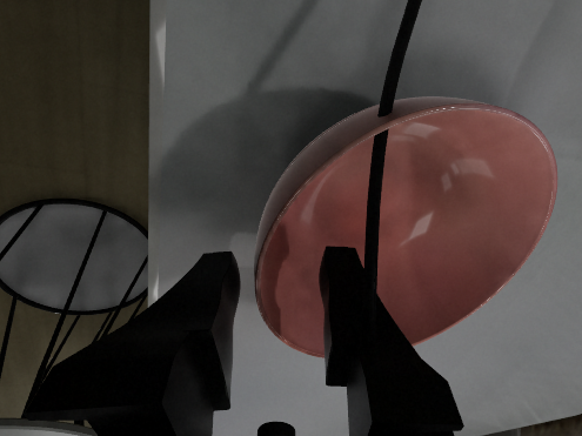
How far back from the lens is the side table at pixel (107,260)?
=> From where the picture was taken, the side table at pixel (107,260) is about 41.3 in away.
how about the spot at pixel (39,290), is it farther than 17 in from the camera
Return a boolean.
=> true
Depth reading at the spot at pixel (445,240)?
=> The spot at pixel (445,240) is at a depth of 7.3 in.
